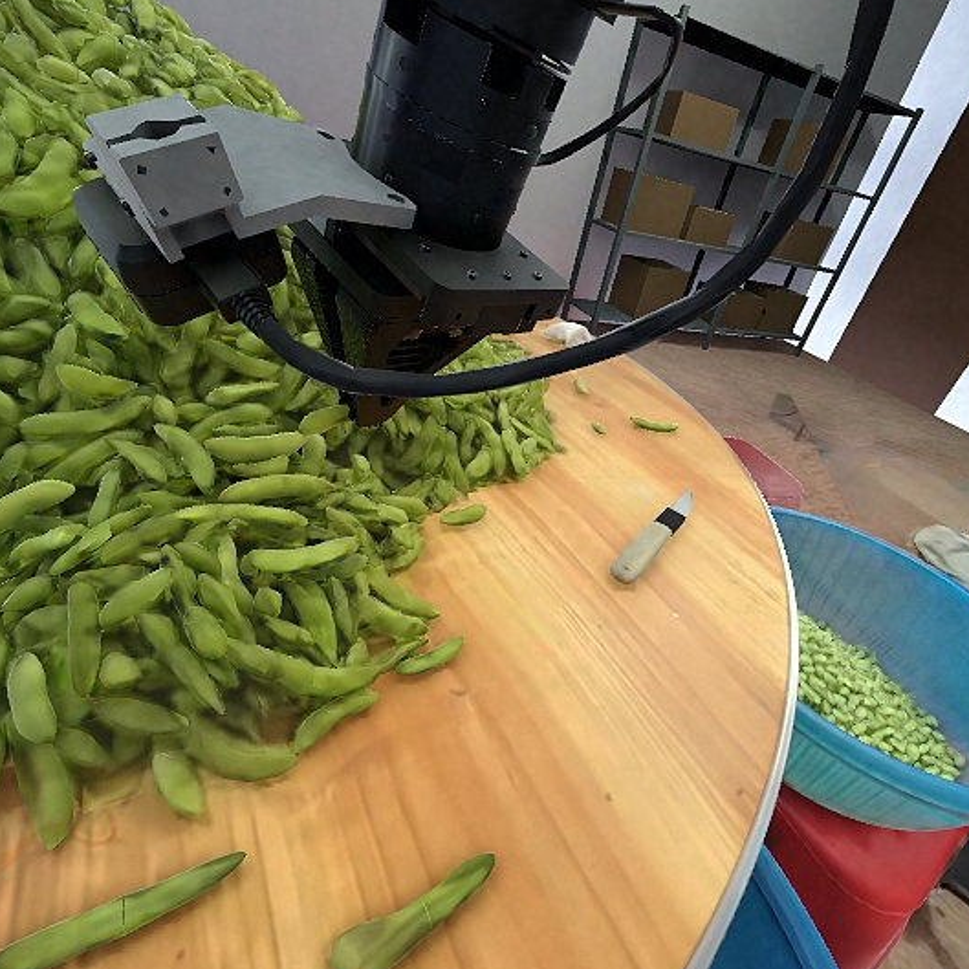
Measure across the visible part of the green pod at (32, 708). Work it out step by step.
True size ≈ 3.4 cm
Endpoints: (19, 657), (41, 743)
Apparent size = sqrt((41 - 19)^2 + (743 - 657)^2) = 89 px
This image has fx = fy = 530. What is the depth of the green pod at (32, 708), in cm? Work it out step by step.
Depth = focal length * true size / apparent size = 530 * 3.4 / 89 = 20.2 cm
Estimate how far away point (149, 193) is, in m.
0.107
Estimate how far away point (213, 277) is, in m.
0.136
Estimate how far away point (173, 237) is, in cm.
12.2
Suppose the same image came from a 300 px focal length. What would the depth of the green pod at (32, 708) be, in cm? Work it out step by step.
Depth = focal length * true size / apparent size = 300 * 3.4 / 89 = 11.5 cm
